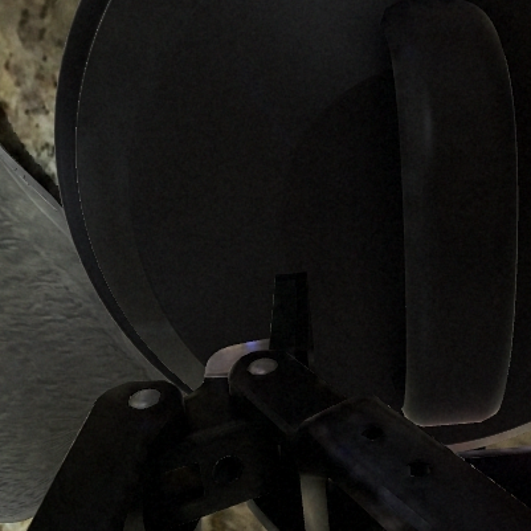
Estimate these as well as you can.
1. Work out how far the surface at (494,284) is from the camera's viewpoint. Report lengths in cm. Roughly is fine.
18 cm.
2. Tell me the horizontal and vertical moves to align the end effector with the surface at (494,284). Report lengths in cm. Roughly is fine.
Right 1 cm and down 0 cm.
